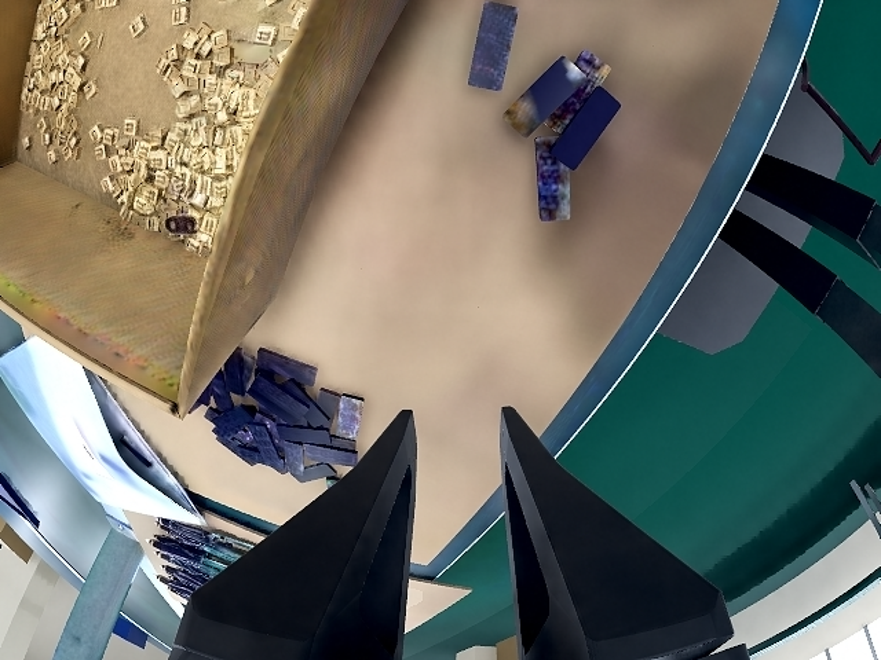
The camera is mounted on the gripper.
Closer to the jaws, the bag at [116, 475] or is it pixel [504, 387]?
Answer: Pixel [504, 387]
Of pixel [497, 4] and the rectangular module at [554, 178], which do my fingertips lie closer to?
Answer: The rectangular module at [554, 178]
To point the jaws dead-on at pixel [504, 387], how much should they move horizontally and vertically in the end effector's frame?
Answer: Right 0.021 meters and down 0.029 meters
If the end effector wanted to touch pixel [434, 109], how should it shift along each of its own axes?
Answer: Left 0.008 meters, up 0.079 meters and forward 0.050 meters
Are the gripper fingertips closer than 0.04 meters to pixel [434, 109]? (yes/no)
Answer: No
